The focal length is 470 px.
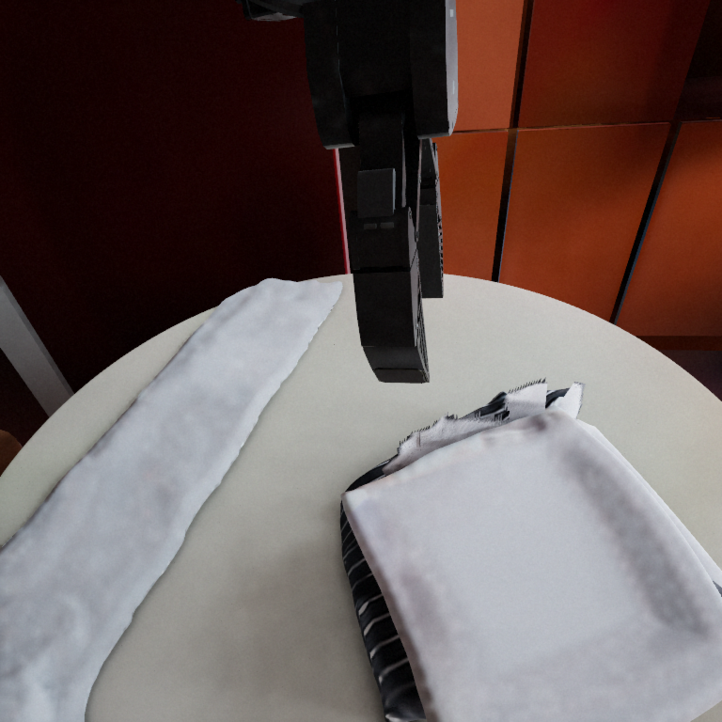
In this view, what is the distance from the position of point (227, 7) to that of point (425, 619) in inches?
32.99

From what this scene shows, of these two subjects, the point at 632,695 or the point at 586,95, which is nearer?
the point at 632,695

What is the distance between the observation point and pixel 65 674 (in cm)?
35.0

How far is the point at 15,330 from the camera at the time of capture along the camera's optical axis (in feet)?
3.838

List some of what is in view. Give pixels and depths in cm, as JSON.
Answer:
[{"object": "folded white shirt", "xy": [429, 440], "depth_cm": 39.8}, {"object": "white cloth", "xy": [80, 546], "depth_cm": 42.9}]

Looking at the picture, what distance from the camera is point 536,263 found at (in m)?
1.478

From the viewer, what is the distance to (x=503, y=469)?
364 mm

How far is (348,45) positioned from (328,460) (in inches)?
15.37

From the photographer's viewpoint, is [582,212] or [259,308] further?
[582,212]

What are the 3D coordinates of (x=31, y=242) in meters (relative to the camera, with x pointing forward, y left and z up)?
(1.002, 0.701, 0.253)

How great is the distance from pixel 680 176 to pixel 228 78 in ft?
3.920

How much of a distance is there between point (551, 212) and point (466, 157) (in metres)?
0.302

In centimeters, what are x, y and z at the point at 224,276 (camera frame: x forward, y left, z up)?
(100.6, 29.2, 18.0)

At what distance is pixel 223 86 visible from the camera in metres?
0.773

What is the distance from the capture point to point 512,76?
117.0 cm

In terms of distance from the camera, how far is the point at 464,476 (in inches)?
14.28

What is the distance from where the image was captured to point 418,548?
32.2 centimetres

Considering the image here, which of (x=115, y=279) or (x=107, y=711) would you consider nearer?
(x=107, y=711)
